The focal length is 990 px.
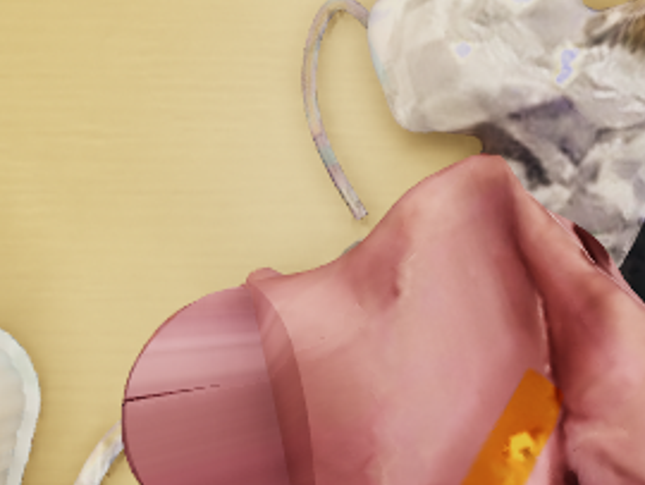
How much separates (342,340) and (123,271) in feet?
0.463

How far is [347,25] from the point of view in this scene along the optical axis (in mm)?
326

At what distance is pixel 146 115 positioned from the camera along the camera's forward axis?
0.337 meters

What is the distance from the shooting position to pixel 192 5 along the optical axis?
335 millimetres

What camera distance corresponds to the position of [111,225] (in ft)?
1.112

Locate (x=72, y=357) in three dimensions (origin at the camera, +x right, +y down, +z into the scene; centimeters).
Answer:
(-8.1, 3.8, 34.1)

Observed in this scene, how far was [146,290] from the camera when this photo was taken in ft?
1.106

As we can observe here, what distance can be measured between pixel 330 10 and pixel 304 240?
0.242ft

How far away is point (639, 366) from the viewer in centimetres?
20.5

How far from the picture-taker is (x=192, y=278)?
1.098 ft

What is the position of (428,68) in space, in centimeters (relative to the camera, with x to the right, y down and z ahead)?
(3.2, -5.2, 29.8)

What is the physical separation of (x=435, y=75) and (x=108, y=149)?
112 millimetres

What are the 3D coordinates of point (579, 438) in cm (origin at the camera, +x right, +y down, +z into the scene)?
(5.7, 4.3, 21.1)

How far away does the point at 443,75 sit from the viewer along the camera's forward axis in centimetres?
29.6

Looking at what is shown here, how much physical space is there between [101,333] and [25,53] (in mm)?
94

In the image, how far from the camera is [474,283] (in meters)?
0.218
